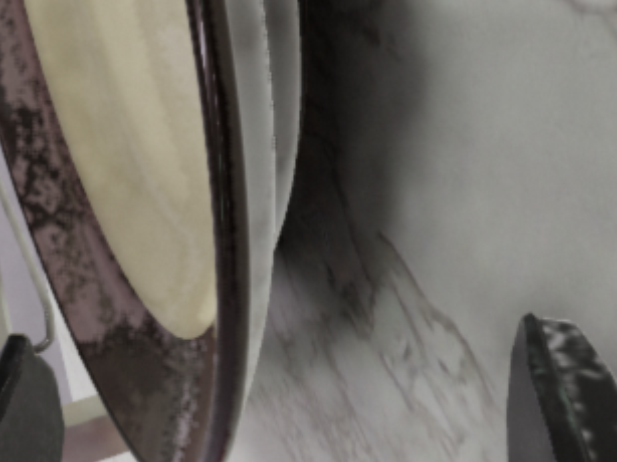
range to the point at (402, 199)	5.9 inches
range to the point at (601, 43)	3.9 inches
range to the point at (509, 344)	5.3 inches
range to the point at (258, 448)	10.4 inches
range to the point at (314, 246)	7.4 inches
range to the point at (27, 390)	3.5 inches
